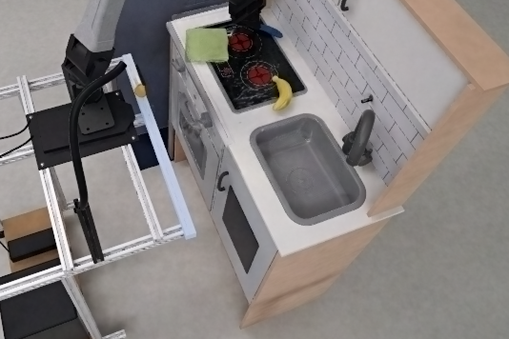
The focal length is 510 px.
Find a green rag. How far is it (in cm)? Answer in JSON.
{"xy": [205, 51], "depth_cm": 124.8}
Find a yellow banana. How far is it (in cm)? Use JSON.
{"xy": [286, 98], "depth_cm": 115.3}
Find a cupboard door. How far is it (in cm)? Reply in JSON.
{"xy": [421, 88], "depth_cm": 79.6}
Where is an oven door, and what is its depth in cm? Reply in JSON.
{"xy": [205, 164], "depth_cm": 137.3}
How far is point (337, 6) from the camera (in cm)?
95.9
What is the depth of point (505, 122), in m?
2.022
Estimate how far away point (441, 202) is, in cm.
180.9
